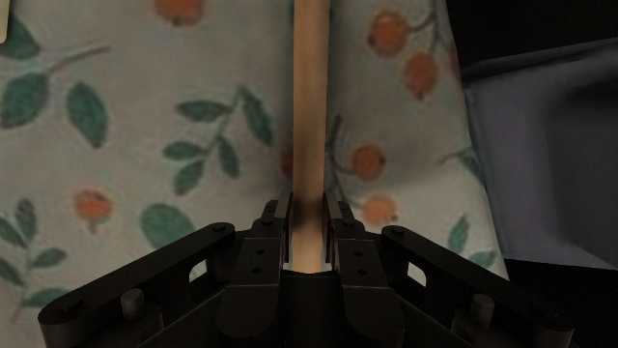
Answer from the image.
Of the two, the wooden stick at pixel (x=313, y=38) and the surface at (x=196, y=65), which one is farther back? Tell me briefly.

Looks like the surface at (x=196, y=65).

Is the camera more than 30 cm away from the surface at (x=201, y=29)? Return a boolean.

False

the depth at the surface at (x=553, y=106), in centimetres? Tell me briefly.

Depth: 32.4 cm.

